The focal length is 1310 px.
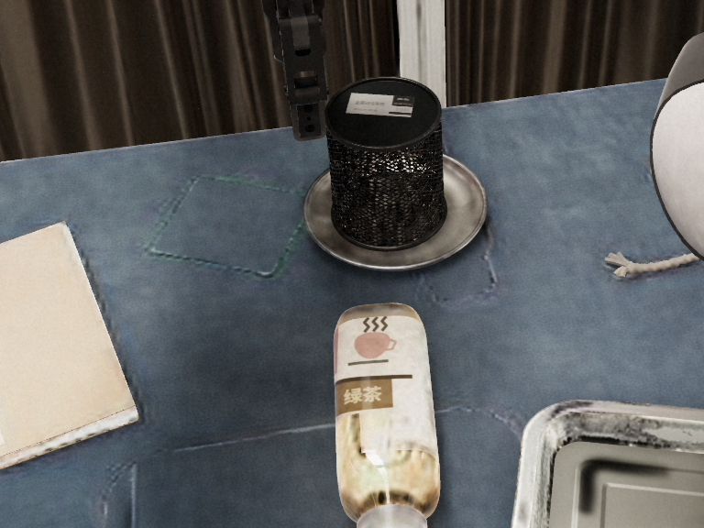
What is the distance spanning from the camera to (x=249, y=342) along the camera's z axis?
2.974 feet

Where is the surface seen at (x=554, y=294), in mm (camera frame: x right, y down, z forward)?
(142, 22, 920)

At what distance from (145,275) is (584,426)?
34.2 centimetres

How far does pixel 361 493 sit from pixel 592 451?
0.16 meters

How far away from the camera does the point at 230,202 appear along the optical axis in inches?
39.89

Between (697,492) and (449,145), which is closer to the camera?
(697,492)

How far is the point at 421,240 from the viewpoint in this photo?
95.8cm

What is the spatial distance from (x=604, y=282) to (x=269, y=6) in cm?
30.7

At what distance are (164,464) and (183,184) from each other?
27.4cm

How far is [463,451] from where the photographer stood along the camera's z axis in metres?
0.83

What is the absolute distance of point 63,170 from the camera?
1055 millimetres

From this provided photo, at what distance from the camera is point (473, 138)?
1.05m

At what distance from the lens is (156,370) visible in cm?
89.3

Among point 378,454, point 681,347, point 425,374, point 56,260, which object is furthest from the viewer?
point 56,260

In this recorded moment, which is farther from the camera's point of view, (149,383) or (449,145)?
(449,145)

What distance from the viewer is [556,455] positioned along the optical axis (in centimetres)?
81.9

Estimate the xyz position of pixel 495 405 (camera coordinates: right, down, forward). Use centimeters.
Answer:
(9.4, 9.2, 85.2)
